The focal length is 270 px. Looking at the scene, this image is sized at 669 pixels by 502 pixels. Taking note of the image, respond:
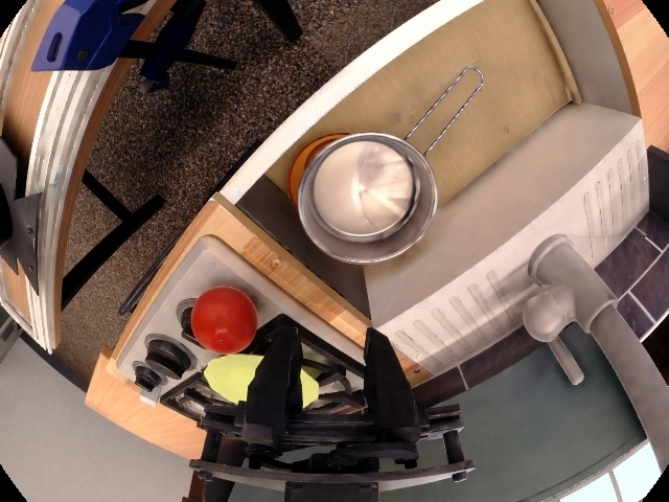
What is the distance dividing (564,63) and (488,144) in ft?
0.444

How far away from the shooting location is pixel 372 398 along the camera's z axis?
0.289 feet

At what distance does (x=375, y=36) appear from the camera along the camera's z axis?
1.608ft

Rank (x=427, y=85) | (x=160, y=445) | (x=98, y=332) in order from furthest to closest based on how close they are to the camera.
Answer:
(x=98, y=332) → (x=160, y=445) → (x=427, y=85)

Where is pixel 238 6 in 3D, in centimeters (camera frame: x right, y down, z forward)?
(-22.6, -57.6, 43.4)

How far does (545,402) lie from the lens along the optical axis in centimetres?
13.7

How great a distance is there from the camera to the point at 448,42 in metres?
0.172

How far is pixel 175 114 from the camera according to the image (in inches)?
22.46

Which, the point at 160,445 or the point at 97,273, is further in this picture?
the point at 97,273

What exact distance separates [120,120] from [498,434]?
3.250ft

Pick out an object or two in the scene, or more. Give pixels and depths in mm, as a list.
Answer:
- stove knob (159, 357): 206 mm
- red tomato (232, 322): 147 mm
- faucet (624, 354): 89 mm
- tap lever (541, 325): 149 mm

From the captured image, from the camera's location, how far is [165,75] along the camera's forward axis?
0.479 feet

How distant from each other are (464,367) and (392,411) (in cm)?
21.5

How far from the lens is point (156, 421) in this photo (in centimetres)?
46.3

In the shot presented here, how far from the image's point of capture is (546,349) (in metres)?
0.168

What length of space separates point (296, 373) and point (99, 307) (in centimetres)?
144.4

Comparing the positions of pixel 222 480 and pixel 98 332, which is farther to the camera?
pixel 98 332

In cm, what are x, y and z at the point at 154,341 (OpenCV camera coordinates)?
(-16.9, 8.5, 20.7)
